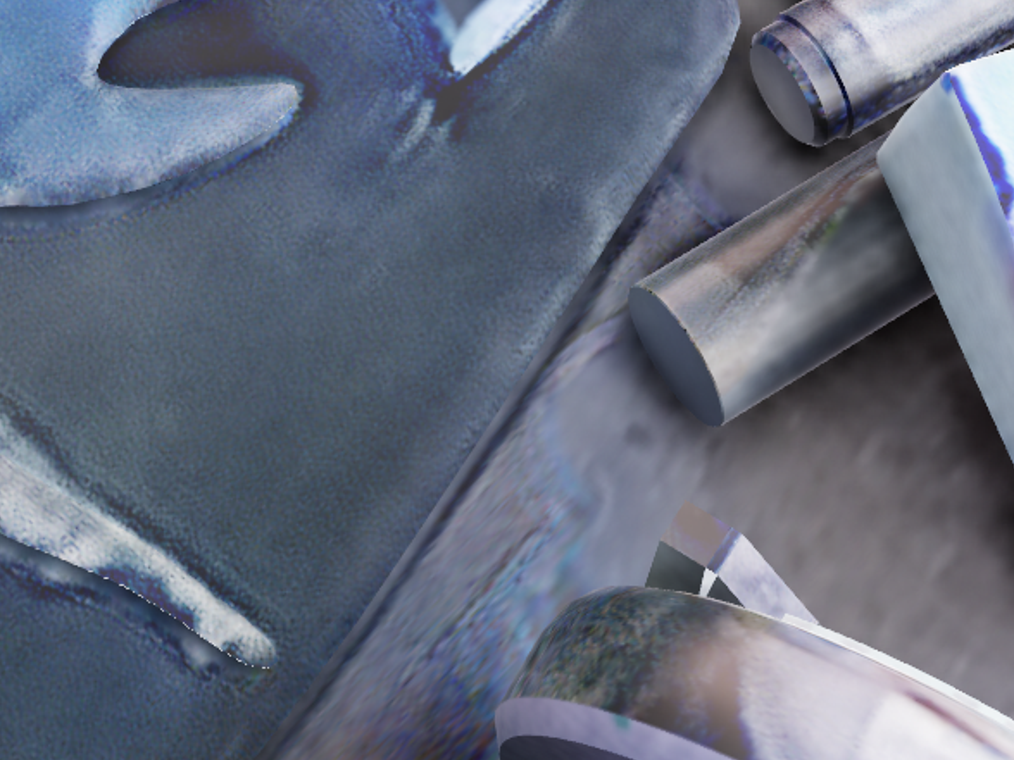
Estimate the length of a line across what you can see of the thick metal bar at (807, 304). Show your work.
Actual size ~ 5.0 cm
Edges: (753, 213), (837, 354)
Size in pixels = sqrt((837 - 753)**2 + (354 - 213)**2) = 164 px
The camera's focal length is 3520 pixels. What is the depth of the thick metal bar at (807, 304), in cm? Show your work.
Depth = focal length * actual size / size in pixels = 3520 * 5.0 / 164 = 107.3 cm
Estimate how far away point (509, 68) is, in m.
1.11
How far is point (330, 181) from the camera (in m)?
1.10
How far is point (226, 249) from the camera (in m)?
1.09
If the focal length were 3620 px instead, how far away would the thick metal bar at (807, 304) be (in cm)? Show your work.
Depth = focal length * actual size / size in pixels = 3620 * 5.0 / 164 = 110.4 cm
